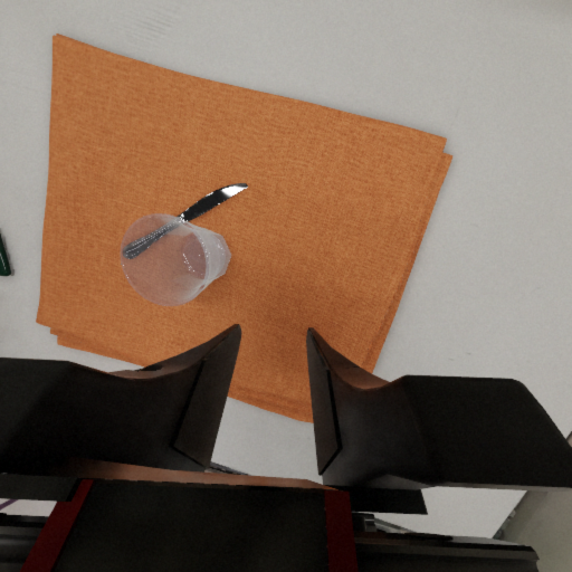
How big is the gap between the gripper tips and the silver table knife? Tell me briefly. Answer: Approximately 20.2 centimetres.
How far forward is the translucent drinking cup, measured from the fingertips along where the gripper points? Tell me briefly. Answer: Around 11.1 centimetres forward.
how far ahead along the gripper direction is the surface at [484, 295]
Tell me briefly. Answer: Estimated 10.7 centimetres.
so is the translucent drinking cup left of the tool tip or what Answer: yep
Approach-axis distance from fingertips to the surface at [361, 82], please. Tell me briefly. Answer: It's 24.3 centimetres.
Need to know: does aligning with the surface at [477, 250] require a leftward move of the jaws? Answer: nope
